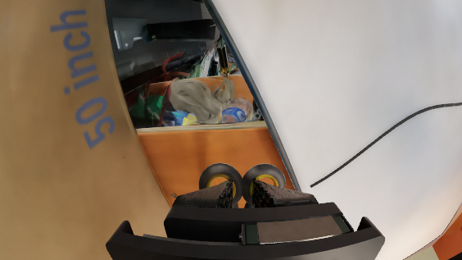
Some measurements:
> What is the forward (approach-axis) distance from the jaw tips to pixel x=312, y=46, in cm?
2.5 cm.
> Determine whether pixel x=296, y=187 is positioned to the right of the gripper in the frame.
Yes
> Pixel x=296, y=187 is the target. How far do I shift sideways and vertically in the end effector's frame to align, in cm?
In the gripper's own frame, pointing the fingers straight at pixel x=296, y=187 calls for a shift of 6.9 cm right and 4.0 cm down.
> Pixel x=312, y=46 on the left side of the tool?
No
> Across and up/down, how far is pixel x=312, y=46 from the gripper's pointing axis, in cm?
It's 6.3 cm right and 11.9 cm up in the gripper's frame.
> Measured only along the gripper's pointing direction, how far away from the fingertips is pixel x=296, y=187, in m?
That'd be 0.063 m.
